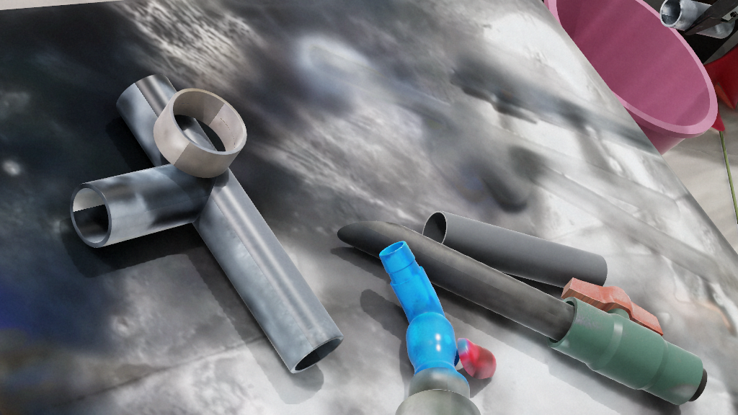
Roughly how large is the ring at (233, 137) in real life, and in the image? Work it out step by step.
True span ≈ 4.3 cm
Edges: (164, 109), (235, 157)
Span in pixels = √((235 − 164)² + (157 − 109)²) = 86 px
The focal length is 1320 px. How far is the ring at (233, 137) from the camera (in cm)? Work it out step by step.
Distance = focal length × true span / span in pixels = 1320 × 4.3 / 86 = 66.0 cm
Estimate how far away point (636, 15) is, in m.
1.250
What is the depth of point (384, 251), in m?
0.729
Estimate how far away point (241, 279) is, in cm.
66.5
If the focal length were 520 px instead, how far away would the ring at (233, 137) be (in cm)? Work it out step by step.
Distance = focal length × true span / span in pixels = 520 × 4.3 / 86 = 26.0 cm
